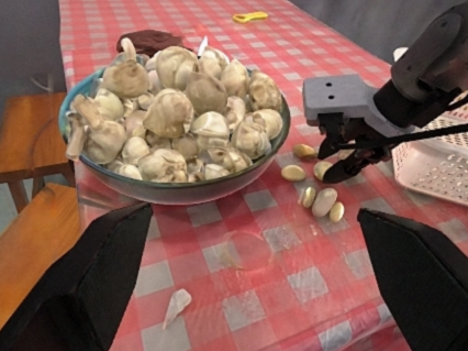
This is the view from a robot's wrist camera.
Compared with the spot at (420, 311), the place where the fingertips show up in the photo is higher.
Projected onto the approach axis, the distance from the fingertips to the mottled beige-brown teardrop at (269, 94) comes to 24.2 cm.
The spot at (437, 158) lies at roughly 31.4 cm from the camera.
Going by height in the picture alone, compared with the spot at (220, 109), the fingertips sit lower.
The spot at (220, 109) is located 21.7 cm from the end effector's fingertips.
